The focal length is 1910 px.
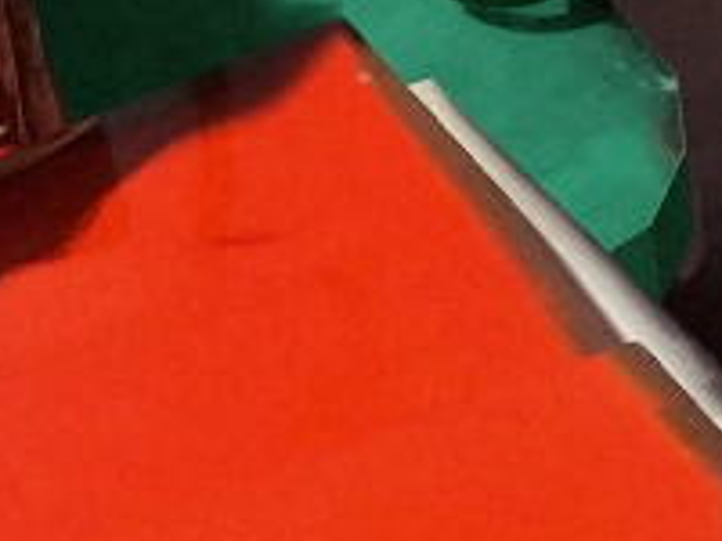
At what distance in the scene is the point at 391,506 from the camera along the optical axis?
252mm

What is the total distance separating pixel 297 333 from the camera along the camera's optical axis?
0.944ft

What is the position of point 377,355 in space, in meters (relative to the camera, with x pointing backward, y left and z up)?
(-0.279, -0.002, -0.012)

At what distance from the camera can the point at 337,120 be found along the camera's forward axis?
0.34m

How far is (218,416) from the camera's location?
275mm

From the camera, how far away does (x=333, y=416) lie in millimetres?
270

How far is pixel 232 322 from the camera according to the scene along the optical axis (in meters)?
0.29

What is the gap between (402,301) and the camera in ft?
0.95

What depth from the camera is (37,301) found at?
0.31 metres

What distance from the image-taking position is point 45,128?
387 millimetres
